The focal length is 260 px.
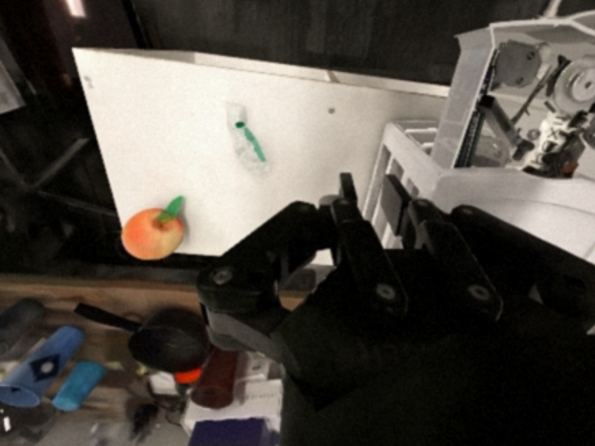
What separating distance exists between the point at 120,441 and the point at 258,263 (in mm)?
1254

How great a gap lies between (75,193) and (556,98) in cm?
179.7

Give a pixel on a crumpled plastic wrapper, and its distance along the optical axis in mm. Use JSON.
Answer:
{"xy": [247, 146], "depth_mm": 340}

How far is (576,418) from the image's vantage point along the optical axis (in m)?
0.03

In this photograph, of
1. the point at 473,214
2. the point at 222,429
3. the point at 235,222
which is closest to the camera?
the point at 473,214

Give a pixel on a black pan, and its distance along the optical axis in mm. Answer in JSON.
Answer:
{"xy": [163, 341], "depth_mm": 755}

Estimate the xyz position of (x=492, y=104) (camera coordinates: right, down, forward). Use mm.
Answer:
(159, -98, 182)

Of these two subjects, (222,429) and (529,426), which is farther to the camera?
(222,429)

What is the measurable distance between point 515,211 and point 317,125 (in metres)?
0.24

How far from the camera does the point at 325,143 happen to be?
0.35 m

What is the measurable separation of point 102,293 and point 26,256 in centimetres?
66.6

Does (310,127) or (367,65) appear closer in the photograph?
(310,127)

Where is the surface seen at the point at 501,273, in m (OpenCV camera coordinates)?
(0.084, 0.019, 0.100)

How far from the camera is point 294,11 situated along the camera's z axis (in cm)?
90.1

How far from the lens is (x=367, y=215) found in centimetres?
39.3

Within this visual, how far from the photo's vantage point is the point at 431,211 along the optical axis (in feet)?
0.36

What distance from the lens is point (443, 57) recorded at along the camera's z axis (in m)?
0.92

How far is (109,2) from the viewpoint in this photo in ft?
1.85

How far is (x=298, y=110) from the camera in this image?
0.33 m
